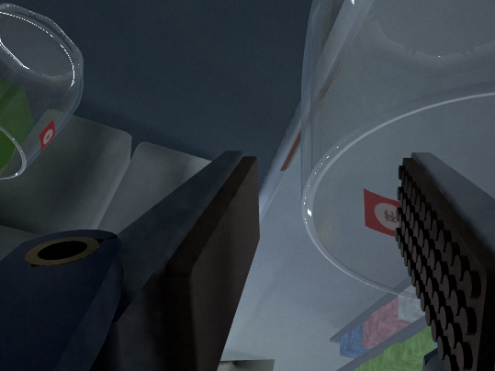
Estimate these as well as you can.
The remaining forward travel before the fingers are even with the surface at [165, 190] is 24.6 centimeters.
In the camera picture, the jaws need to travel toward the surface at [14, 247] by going down.
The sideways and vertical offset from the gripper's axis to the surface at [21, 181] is 21.5 centimeters left and 6.0 centimeters down.
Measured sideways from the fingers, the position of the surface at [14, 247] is 20.2 centimeters left.
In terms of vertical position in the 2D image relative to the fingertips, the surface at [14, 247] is further down.
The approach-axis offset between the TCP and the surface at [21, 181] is 20.8 centimeters.
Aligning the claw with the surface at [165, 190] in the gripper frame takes 12.6 centimeters left and 7.8 centimeters down.
